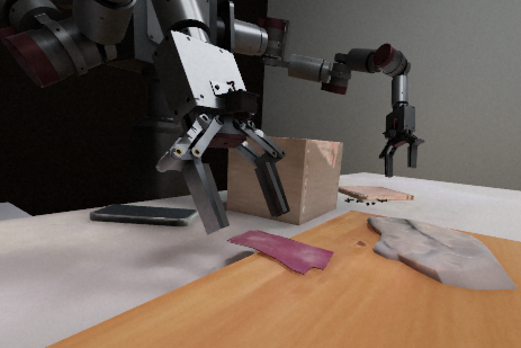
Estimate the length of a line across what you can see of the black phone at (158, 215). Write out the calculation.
True size ~ 14.5 cm
Endpoints: (90, 211), (195, 218)
Size in the image = sqrt((195 - 90)**2 + (218 - 211)**2) = 105 px
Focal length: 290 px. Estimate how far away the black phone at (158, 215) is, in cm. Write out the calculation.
Depth = focal length * true size / size in the image = 290 * 14.5 / 105 = 40.0 cm
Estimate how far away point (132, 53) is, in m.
0.73
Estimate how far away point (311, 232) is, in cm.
35.0
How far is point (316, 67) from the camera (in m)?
1.10
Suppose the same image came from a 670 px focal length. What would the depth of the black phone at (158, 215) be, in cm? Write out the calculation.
Depth = focal length * true size / size in the image = 670 * 14.5 / 105 = 92.5 cm
